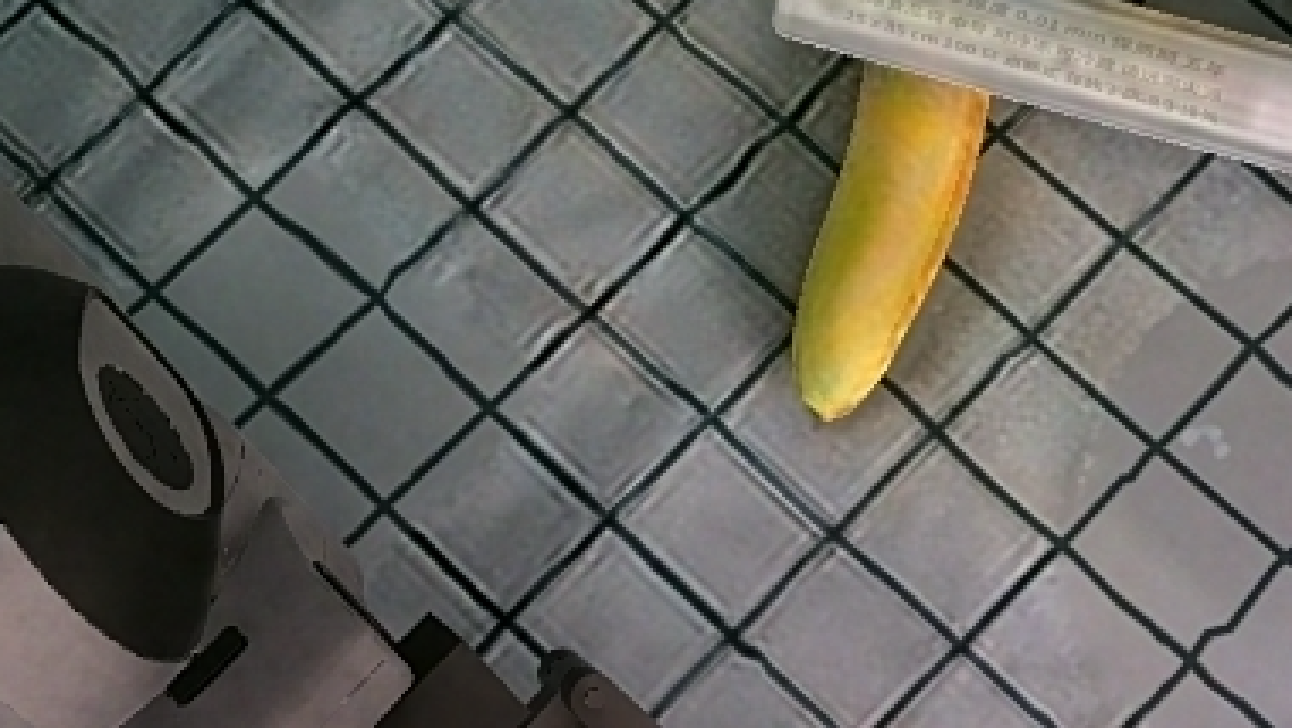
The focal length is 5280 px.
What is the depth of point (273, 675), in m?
1.182
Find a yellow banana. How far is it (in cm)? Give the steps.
Location: (923, 144)
Endpoints: (819, 233), (938, 265)
Apparent size = √((938 − 819)² + (265 − 233)²) = 123 px
True size ≈ 3.4 cm
Distance from the camera = focal length × true size ÷ apparent size = 5280 × 3.4 ÷ 123 = 146.0 cm
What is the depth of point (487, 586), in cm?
142.5
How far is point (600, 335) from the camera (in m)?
1.455
